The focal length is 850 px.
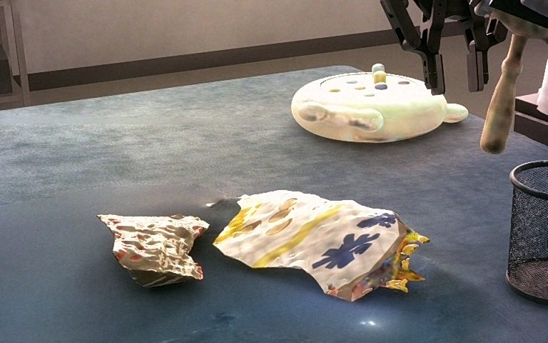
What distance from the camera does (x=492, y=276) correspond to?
75.0 centimetres

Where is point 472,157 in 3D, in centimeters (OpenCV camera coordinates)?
(24.4, -1.7, 104.0)

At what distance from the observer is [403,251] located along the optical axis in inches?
28.97

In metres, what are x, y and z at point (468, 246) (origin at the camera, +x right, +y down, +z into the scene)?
(0.185, 0.072, 0.806)

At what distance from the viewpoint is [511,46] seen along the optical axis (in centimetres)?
70.2

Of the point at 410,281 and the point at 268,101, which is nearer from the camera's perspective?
the point at 410,281

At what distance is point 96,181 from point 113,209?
92 mm

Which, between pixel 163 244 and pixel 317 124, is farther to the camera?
pixel 317 124

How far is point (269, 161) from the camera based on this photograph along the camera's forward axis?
104.3cm

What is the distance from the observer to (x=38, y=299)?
2.390ft

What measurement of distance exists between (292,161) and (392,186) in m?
0.143

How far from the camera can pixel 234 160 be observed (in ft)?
3.447

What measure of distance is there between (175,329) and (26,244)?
0.769 feet

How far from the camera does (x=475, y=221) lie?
86.2 cm

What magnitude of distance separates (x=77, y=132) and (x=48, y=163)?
12.5 centimetres

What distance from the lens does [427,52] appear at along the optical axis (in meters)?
0.804

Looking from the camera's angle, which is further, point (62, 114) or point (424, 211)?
point (62, 114)
